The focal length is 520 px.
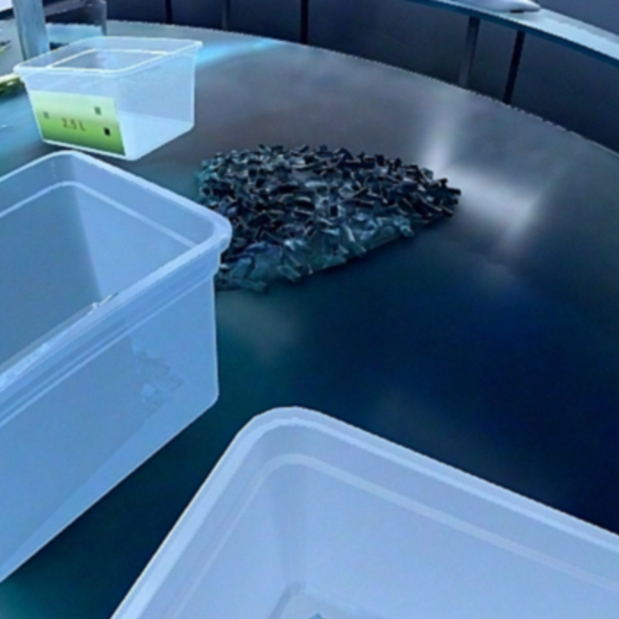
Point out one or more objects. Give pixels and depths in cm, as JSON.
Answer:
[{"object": "clear box", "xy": [82, 107], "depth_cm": 52.0}, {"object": "clear bin", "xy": [38, 418], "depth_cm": 18.2}]

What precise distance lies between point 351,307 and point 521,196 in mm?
297

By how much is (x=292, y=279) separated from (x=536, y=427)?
205mm

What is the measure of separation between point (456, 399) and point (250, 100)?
560mm

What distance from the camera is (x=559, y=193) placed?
56.5cm

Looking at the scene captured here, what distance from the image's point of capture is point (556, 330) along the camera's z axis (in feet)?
1.24

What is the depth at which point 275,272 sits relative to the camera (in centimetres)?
39.6

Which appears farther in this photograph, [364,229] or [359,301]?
[364,229]

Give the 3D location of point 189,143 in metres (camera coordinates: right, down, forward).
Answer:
(-0.139, -0.201, 0.585)

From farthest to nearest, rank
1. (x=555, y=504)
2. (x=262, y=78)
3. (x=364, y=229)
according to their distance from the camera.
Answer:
(x=262, y=78) → (x=364, y=229) → (x=555, y=504)

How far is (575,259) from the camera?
46.0 cm

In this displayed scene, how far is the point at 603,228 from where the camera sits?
0.52 metres

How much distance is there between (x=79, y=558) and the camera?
223 millimetres

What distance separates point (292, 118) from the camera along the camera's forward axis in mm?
655

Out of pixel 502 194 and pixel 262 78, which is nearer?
pixel 502 194

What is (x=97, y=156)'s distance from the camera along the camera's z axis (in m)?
0.56

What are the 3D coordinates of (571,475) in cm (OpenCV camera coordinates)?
(16.6, 9.7, 28.1)

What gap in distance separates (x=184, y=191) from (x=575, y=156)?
55.0 cm
